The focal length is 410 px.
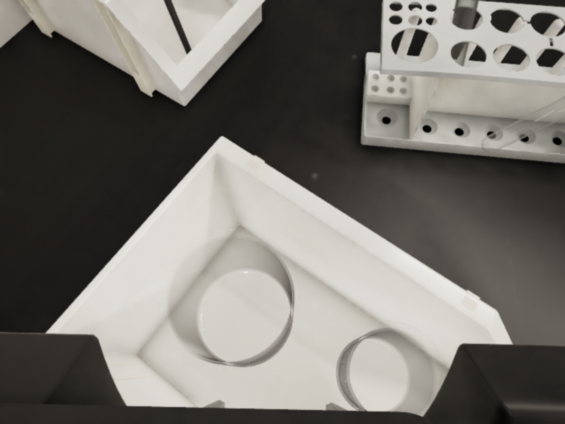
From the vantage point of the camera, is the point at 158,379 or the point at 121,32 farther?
the point at 121,32

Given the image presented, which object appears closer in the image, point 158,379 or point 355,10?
point 158,379

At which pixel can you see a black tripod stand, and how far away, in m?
(176,23), 0.344 m

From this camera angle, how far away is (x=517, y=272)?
1.043 ft

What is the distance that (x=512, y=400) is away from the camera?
0.141 ft

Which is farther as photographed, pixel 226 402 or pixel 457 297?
pixel 226 402

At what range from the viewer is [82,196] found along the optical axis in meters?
0.347

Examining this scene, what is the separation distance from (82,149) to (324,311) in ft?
0.837

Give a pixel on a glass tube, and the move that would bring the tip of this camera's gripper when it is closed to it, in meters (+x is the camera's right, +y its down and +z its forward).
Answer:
(521, 127), offset (0.188, -0.139, 0.164)

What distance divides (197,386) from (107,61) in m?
0.316

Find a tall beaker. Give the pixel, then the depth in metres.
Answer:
(237, 278), 0.313 metres

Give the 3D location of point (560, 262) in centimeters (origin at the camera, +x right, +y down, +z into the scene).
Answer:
(21.9, 4.0, 32.0)

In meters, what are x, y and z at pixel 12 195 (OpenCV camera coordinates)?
(-0.231, -0.014, 0.349)

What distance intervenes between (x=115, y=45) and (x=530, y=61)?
0.325m

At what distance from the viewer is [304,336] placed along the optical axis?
299mm

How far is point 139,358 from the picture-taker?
0.294 meters

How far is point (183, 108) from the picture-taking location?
0.379m

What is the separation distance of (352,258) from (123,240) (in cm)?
19.8

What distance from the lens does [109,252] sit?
32.9 centimetres

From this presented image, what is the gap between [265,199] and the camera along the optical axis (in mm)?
243
